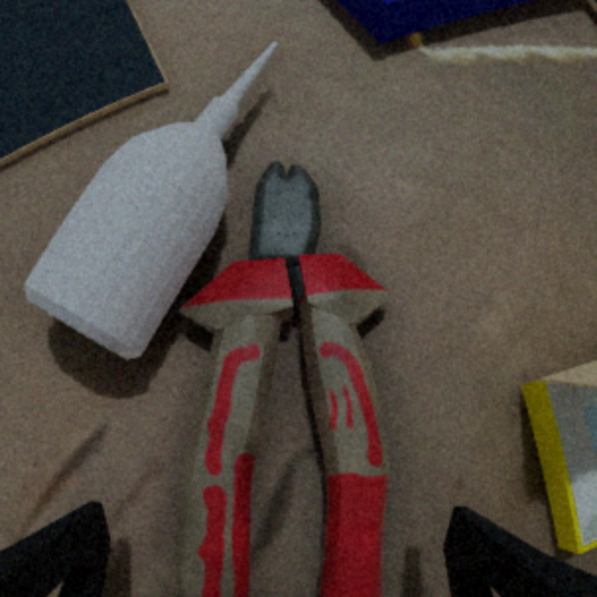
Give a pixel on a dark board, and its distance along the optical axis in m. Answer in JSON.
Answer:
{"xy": [2, 4], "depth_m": 0.196}

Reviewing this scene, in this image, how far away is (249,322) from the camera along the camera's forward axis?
0.141m

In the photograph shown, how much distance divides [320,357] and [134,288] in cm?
5.3

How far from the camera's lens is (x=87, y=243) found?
0.122 metres

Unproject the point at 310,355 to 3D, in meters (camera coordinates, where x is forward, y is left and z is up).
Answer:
(0.142, -0.003, -0.016)

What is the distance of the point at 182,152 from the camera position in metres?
0.134

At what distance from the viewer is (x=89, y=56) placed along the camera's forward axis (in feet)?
0.601

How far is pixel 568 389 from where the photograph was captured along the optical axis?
0.461 ft

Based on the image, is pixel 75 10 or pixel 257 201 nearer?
pixel 257 201

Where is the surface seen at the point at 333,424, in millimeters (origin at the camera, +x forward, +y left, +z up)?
(134, -10, -33)

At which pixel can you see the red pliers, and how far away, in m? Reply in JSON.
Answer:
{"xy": [337, 308], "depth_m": 0.143}

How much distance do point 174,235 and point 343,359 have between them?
0.056m

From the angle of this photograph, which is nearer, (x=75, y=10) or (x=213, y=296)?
(x=213, y=296)

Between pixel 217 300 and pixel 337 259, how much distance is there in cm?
3.7

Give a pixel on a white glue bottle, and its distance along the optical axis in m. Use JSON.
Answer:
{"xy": [134, 211], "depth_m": 0.126}

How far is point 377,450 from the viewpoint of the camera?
13.2 cm

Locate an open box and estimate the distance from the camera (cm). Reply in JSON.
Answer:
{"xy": [556, 420], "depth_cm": 13.8}

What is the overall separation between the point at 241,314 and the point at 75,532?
0.073 m

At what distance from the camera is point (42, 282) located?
120 mm

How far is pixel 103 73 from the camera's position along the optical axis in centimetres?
18.0
